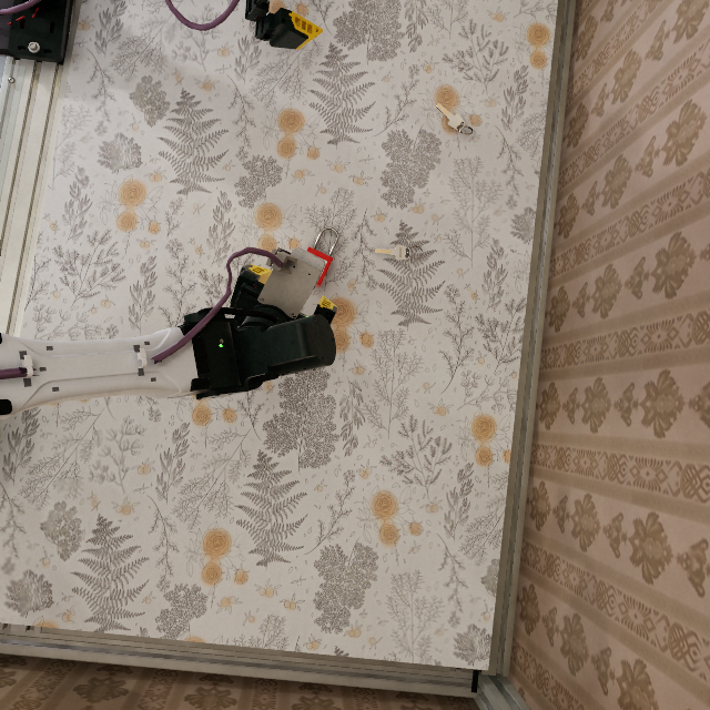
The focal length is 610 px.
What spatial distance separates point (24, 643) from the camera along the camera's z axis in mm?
846

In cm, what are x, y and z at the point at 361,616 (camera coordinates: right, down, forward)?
(0.9, 36.4, 85.0)

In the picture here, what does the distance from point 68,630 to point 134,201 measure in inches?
23.56

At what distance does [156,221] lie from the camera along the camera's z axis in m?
0.87

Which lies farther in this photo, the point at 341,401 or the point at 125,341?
the point at 341,401

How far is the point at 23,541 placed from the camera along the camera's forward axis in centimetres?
81.7

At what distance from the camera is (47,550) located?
32.23 inches

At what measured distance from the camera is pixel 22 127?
0.86 m

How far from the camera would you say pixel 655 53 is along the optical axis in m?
0.72

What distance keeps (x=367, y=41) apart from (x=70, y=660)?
1.00 m

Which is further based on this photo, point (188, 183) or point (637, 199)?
point (188, 183)

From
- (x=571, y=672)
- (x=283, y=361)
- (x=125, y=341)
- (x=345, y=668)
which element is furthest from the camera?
(x=345, y=668)

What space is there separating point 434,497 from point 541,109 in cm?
61.3

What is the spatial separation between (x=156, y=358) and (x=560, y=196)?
2.255 feet

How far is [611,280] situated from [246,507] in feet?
1.85

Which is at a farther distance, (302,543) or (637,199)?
(302,543)

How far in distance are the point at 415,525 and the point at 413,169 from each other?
0.52m

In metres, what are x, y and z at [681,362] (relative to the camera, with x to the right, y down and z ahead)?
(0.314, 0.007, 0.586)

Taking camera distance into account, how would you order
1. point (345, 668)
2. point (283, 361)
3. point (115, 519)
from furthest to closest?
point (345, 668) > point (115, 519) > point (283, 361)

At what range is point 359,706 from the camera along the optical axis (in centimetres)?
83.5

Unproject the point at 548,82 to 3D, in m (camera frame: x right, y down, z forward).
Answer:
(0.301, -0.423, 0.947)

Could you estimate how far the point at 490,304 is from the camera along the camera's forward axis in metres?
0.91

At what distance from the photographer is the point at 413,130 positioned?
91.9 cm
